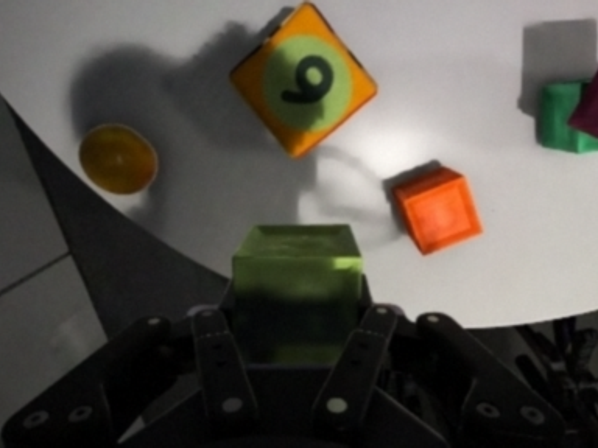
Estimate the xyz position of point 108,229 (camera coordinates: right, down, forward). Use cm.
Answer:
(-57.6, 1.7, 117.2)

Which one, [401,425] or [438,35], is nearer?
[401,425]

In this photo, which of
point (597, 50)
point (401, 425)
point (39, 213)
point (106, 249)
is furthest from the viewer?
point (106, 249)

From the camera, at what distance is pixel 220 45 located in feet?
1.08

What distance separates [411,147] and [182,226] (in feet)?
0.77

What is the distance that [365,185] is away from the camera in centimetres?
35.9

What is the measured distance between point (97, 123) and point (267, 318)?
28.6 centimetres

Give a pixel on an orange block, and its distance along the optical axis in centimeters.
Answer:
[432, 203], 31.0 centimeters

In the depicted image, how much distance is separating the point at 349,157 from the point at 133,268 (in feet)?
3.43

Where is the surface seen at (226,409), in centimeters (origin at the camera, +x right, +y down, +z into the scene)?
(-1.7, 4.5, 9.2)

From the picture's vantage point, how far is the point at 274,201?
14.47 inches

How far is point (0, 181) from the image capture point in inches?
39.42

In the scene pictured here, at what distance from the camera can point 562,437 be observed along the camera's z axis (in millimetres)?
88

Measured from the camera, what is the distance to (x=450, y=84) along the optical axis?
32.9 centimetres

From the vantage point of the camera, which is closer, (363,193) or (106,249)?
(363,193)

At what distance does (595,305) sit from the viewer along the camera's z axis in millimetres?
384

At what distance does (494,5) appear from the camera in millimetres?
309

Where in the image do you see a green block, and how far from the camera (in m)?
(559,101), 0.307 m

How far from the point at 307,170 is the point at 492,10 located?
0.674 feet
